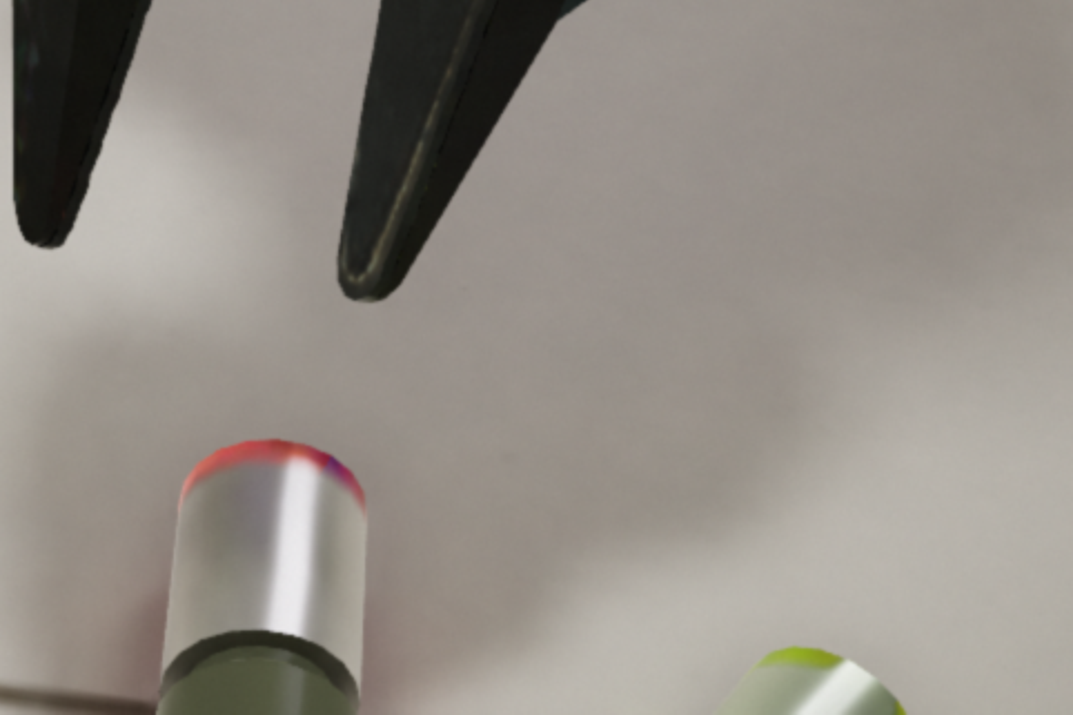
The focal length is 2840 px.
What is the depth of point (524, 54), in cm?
24.8
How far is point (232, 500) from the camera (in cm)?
28.4
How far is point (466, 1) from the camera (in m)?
0.247
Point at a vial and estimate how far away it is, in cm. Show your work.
Pixel: (299, 620)
Endpoints: (171, 575), (364, 582)
Size in the image = √((364 − 171)² + (582 − 575)²) = 193 px
True size ≈ 1.9 cm
Distance = focal length × true size ÷ size in the image = 2840 × 1.9 ÷ 193 = 28.0 cm
